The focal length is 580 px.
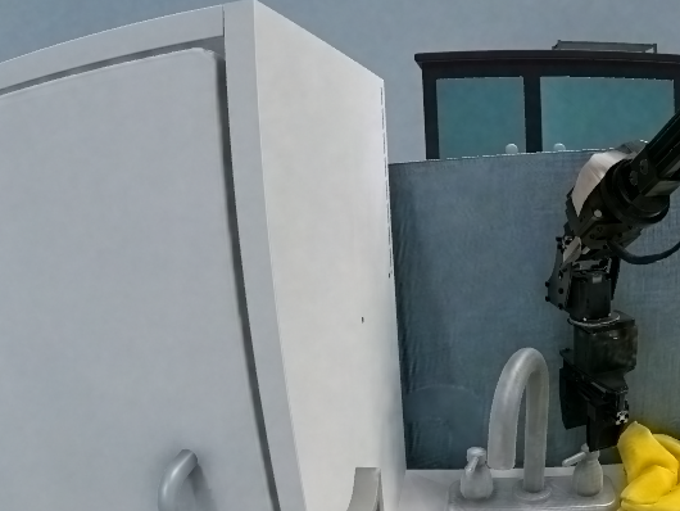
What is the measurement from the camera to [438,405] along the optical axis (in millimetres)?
537

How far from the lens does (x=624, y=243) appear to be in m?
0.378

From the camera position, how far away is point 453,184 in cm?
49.3

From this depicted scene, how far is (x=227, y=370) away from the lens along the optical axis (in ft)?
0.735

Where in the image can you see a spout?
[507,388]

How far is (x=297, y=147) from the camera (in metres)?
0.244

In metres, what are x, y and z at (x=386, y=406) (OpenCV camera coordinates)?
(0.036, 0.120, 0.453)

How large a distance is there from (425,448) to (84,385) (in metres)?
0.389

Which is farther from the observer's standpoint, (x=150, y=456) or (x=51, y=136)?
(x=150, y=456)

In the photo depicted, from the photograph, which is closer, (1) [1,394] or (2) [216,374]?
(2) [216,374]

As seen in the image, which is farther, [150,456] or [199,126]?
[150,456]

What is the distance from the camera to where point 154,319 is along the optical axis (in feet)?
0.744

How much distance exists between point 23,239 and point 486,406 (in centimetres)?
43.1

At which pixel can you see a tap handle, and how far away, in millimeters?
[588,485], 438 millimeters

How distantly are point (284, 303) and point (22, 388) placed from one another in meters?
0.145

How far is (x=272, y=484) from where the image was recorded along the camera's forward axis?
237 millimetres

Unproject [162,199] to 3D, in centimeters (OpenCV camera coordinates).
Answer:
(-6.8, -2.2, 21.6)

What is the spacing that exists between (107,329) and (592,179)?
0.890ft

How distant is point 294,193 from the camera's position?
23.9cm
